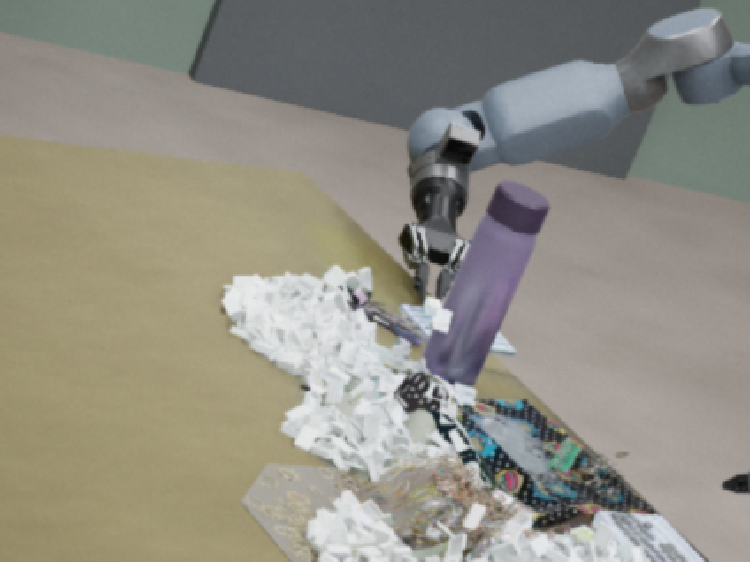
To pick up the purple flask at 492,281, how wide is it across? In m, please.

0.07 metres

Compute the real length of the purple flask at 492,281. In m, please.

0.20 metres

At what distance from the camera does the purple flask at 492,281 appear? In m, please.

3.60 metres

